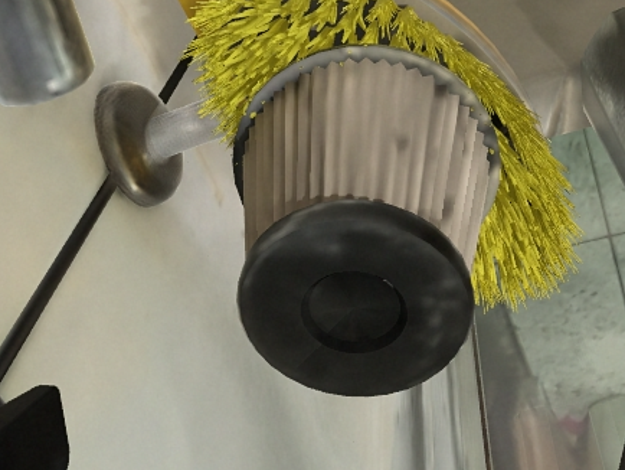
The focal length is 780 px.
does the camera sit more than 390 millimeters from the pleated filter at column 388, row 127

No.

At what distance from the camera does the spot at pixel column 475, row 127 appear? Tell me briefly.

About 193 millimeters.

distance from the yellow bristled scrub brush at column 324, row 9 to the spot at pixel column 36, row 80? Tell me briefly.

I'd say 119 millimeters.

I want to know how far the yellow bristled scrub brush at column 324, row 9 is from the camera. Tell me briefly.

That's 195 millimeters.

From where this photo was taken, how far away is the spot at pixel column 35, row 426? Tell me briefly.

About 106 millimeters.

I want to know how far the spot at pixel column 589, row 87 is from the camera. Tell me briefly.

Looks like 376 millimeters.

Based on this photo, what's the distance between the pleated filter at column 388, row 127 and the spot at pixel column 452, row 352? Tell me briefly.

50 millimeters or so.

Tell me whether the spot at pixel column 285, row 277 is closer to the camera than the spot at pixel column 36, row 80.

No.

